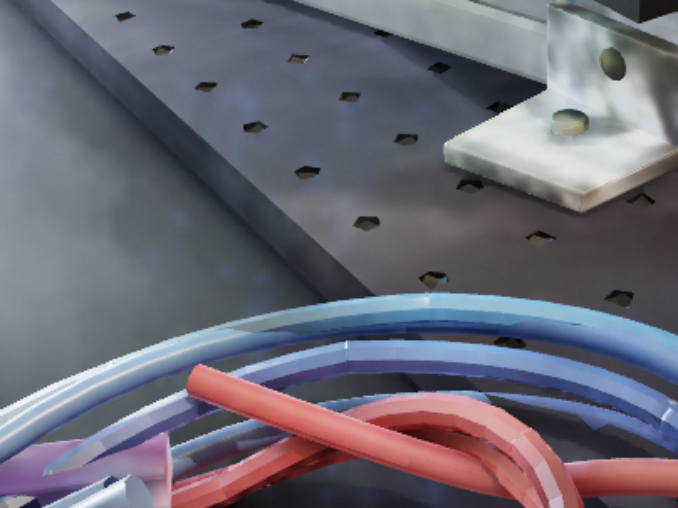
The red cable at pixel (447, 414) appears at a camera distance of 244 millimetres.
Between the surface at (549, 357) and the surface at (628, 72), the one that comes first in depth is the surface at (549, 357).
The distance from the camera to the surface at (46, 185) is 368 millimetres.
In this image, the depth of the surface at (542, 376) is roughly 255 millimetres.
